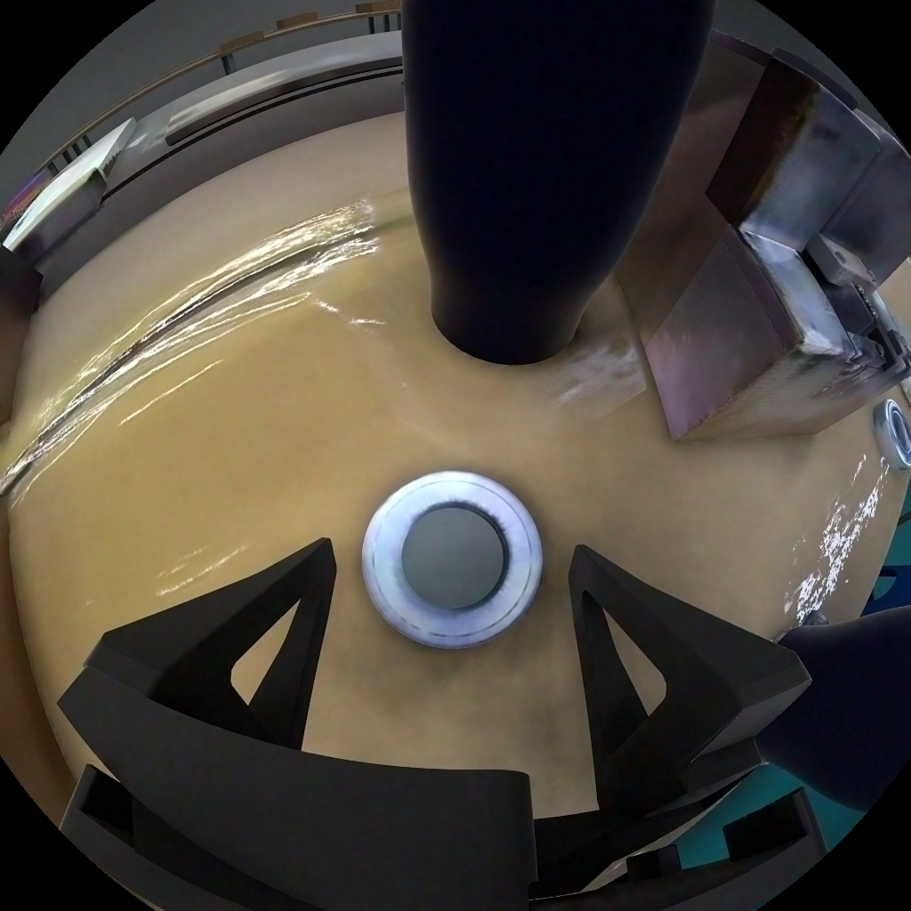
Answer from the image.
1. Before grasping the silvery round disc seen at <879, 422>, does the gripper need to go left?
no
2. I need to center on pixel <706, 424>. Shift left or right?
right
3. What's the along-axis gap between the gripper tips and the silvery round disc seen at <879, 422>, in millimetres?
66
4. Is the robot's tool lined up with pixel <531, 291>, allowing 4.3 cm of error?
no
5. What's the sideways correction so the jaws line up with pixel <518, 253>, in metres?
0.018 right
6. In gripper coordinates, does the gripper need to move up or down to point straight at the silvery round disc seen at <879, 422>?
up
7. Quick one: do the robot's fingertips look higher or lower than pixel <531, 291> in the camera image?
lower
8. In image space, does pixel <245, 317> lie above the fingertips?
yes
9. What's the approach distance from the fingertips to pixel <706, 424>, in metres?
0.035
